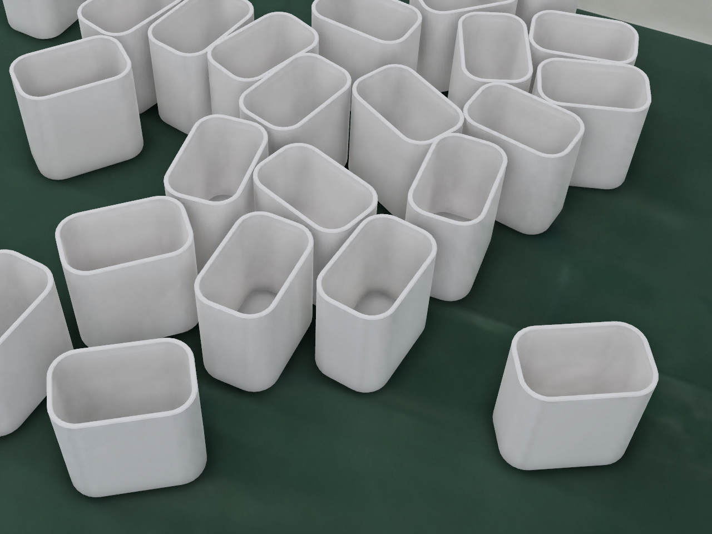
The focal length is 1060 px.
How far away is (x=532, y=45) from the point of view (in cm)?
41.3

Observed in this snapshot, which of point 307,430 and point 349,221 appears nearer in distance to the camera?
point 307,430

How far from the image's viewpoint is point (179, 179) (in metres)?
0.370

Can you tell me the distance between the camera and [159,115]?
0.436 meters

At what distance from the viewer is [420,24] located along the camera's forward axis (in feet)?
1.376

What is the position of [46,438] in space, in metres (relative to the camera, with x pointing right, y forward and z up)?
(-0.099, 0.341, -0.055)

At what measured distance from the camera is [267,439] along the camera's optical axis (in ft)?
1.128

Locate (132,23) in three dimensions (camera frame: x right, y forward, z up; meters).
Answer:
(-0.093, 0.444, 0.102)

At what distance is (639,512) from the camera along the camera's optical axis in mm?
333

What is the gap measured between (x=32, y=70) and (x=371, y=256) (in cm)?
15.0

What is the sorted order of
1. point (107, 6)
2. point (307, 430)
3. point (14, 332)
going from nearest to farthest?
1. point (14, 332)
2. point (307, 430)
3. point (107, 6)

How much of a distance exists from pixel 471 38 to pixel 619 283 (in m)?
0.119

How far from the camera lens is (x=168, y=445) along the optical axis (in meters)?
0.312

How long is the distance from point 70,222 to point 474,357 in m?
0.144

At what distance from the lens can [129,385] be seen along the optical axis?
1.080 feet

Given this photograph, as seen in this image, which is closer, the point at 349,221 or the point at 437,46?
the point at 349,221

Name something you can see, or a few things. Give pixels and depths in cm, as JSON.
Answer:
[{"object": "white plastic housing", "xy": [570, 385], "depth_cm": 35.1}]

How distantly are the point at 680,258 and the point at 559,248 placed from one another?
0.150 feet
